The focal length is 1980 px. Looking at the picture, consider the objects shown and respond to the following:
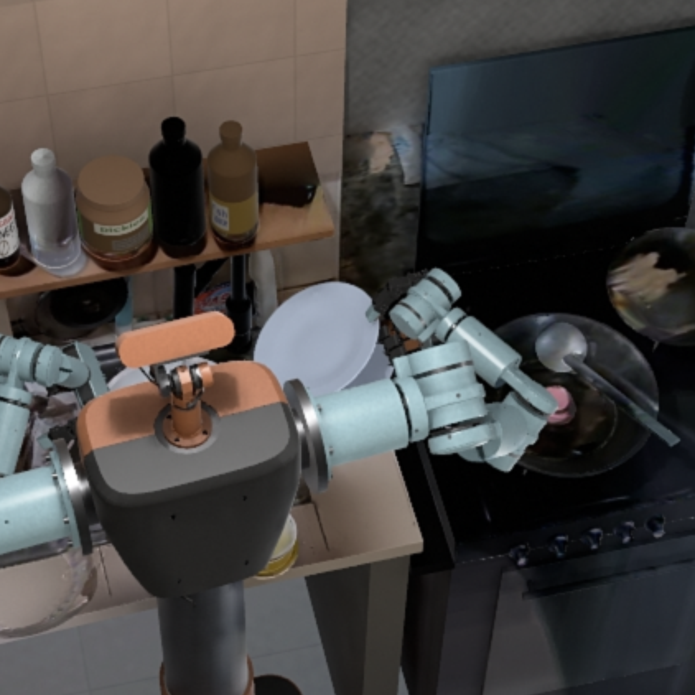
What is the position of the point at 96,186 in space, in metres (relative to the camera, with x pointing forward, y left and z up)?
(3.103, 0.393, 0.252)

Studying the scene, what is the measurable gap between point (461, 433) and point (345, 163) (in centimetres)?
79.2

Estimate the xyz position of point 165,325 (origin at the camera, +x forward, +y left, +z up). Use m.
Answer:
(2.612, 0.240, 0.029)

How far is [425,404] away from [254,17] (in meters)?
0.70

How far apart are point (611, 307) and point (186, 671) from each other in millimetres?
1097

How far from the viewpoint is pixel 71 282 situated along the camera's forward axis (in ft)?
10.40

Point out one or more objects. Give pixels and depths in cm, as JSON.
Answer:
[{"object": "brown sauce bottle", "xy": [241, 216], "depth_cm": 315.6}, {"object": "translucent bottle", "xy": [58, 229], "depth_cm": 310.0}, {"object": "wok", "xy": [662, 284], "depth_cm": 367.2}, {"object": "black oven door", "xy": [569, 606], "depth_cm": 370.6}, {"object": "stove glass lid", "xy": [618, 137], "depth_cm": 352.7}]

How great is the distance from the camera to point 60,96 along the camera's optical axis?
313.1 centimetres

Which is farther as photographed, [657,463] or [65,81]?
[657,463]

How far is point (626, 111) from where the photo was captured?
3.48m

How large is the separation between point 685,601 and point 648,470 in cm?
44.2

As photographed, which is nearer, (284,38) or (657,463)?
(284,38)

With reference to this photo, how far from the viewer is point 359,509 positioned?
133.04 inches

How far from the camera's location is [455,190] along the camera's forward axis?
353.5cm

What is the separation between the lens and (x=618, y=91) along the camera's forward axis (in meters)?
3.43

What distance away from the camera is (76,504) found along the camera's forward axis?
267.7 centimetres

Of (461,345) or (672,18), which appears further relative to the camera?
(672,18)

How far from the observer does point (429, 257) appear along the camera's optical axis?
12.047ft
